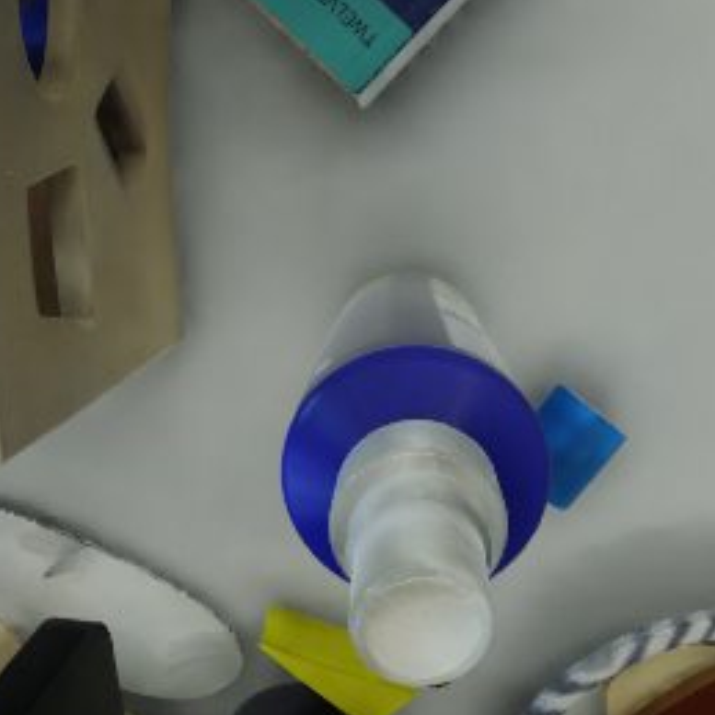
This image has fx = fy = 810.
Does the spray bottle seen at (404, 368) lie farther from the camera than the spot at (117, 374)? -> no
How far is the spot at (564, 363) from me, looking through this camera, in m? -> It's 0.280 m away.
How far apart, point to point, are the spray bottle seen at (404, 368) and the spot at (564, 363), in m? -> Close to 0.153 m.
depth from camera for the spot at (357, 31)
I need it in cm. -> Around 21.9 cm.
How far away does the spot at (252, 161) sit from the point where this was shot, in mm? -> Close to 271 mm.
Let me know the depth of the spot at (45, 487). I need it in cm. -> 29.9 cm from the camera.
